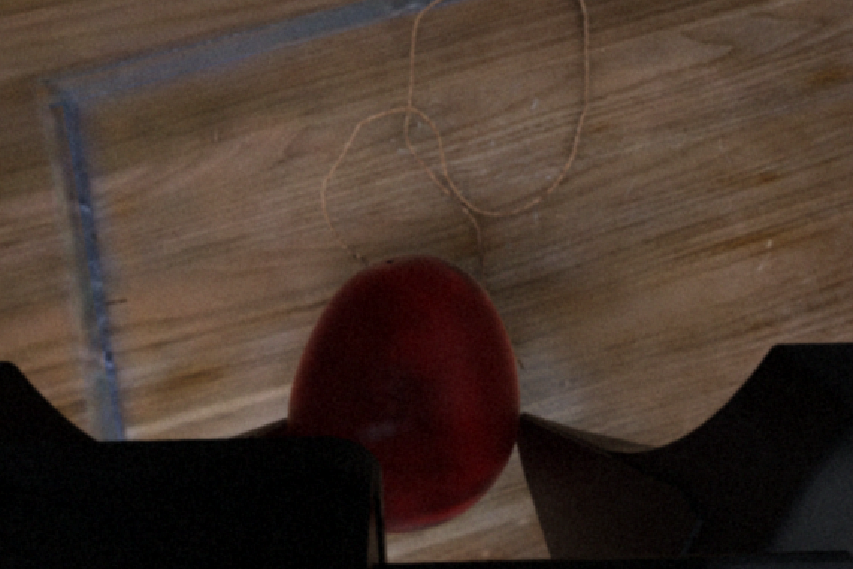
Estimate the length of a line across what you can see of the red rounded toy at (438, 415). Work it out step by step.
Real span: about 7.2 cm
Opposite edges: (328, 303), (499, 476)
Span in pixels = sqrt((499 - 328)^2 + (476 - 303)^2) = 243 px
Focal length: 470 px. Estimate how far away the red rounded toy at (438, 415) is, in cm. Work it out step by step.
Depth = focal length * real span / span in pixels = 470 * 7.2 / 243 = 13.9 cm
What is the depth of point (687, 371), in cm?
30.0
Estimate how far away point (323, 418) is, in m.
0.128
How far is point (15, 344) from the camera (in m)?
0.303
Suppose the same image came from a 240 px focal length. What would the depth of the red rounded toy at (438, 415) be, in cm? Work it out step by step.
Depth = focal length * real span / span in pixels = 240 * 7.2 / 243 = 7.1 cm
